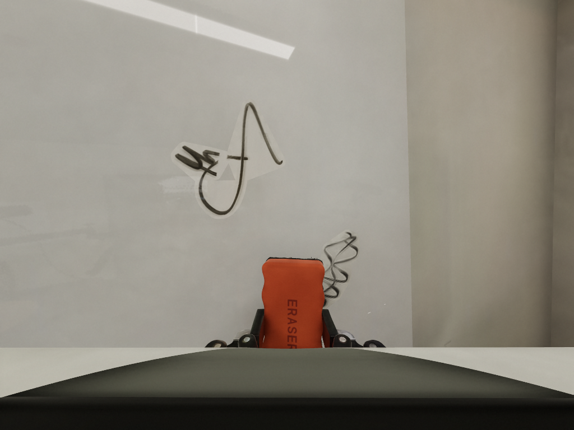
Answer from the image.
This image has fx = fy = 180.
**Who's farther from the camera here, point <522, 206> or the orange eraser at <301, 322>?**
point <522, 206>

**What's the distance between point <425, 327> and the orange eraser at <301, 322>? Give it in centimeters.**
46.7 centimetres

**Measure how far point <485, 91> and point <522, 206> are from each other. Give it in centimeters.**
48.5 centimetres

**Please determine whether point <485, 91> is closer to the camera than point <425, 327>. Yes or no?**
no

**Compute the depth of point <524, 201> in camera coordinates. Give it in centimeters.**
70.6 centimetres

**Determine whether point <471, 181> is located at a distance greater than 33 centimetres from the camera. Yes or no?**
yes

